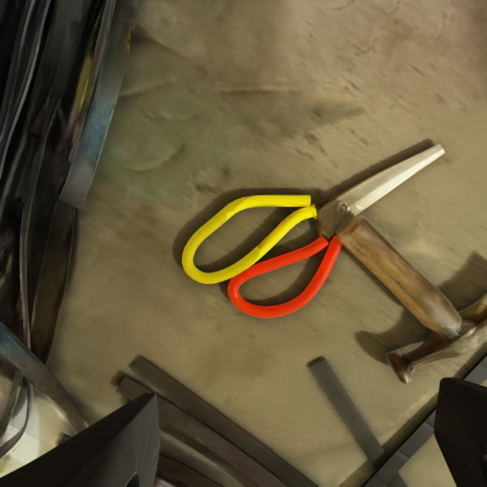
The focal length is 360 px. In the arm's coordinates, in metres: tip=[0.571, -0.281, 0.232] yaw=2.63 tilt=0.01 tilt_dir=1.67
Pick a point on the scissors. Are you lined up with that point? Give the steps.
Scissors: pixel (349, 203)
Where the gripper would land: (256, 225)
Offset right in the picture ≈ 0.072 m
Offset up in the picture ≈ 0.019 m
Picture right, in the arm's axes = (cos(yaw), sin(yaw)) = (cos(2.63), sin(2.63)) = (-0.872, 0.490)
Picture up, in the arm's axes = (-sin(yaw), cos(yaw)) = (-0.490, -0.872)
Move = offset right · picture right + offset up · picture up = 0.072 · (-0.872, 0.490) + 0.019 · (-0.490, -0.872) = (-0.072, 0.019) m
New position = tip + move = (0.571, -0.281) + (-0.072, 0.019) = (0.499, -0.262) m
Distance to move = √((-0.072)² + 0.019²) = 0.074 m
Lined up (within 0.02 m)? 0.074 ≥ 0.02, so no
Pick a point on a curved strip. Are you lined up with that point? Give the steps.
Curved strip: pixel (37, 369)
Where the gripper would land: (256, 225)
Offset right in the picture ≈ -0.178 m
Offset up in the picture ≈ -0.116 m
Picture right, in the arm's axes = (cos(yaw), sin(yaw)) = (cos(2.63), sin(2.63)) = (-0.872, 0.490)
Picture up, in the arm's axes = (-sin(yaw), cos(yaw)) = (-0.490, -0.872)
Move = offset right · picture right + offset up · picture up = -0.178 · (-0.872, 0.490) + (-0.116) · (-0.490, -0.872) = (0.212, 0.014) m
New position = tip + move = (0.571, -0.281) + (0.212, 0.014) = (0.783, -0.267) m
Distance to move = √(0.212² + 0.014²) = 0.212 m
Lined up (within 0.02 m)? 0.212 ≥ 0.02, so no
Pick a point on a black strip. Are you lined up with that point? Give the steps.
Black strip: pixel (389, 465)
Where the gripper would land: (256, 225)
Offset right in the picture ≈ 0.128 m
Offset up in the picture ≈ -0.228 m
Picture right, in the arm's axes = (cos(yaw), sin(yaw)) = (cos(2.63), sin(2.63)) = (-0.872, 0.490)
Picture up, in the arm's axes = (-sin(yaw), cos(yaw)) = (-0.490, -0.872)
Move = offset right · picture right + offset up · picture up = 0.128 · (-0.872, 0.490) + (-0.228) · (-0.490, -0.872) = (0.000, 0.262) m
New position = tip + move = (0.571, -0.281) + (0.000, 0.262) = (0.571, -0.019) m
Distance to move = √(0.000² + 0.262²) = 0.262 m
Lined up (within 0.02 m)? 0.262 ≥ 0.02, so no
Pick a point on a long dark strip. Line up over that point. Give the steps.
Long dark strip: pixel (202, 433)
Where the gripper would land: (256, 225)
Offset right in the picture ≈ -0.047 m
Offset up in the picture ≈ -0.193 m
Picture right, in the arm's axes = (cos(yaw), sin(yaw)) = (cos(2.63), sin(2.63)) = (-0.872, 0.490)
Picture up, in the arm's axes = (-sin(yaw), cos(yaw)) = (-0.490, -0.872)
Move = offset right · picture right + offset up · picture up = -0.047 · (-0.872, 0.490) + (-0.193) · (-0.490, -0.872) = (0.136, 0.145) m
New position = tip + move = (0.571, -0.281) + (0.136, 0.145) = (0.707, -0.136) m
Distance to move = √(0.136² + 0.145²) = 0.199 m
Lined up to begin with (within 0.02 m)? 0.199 ≥ 0.02, so no
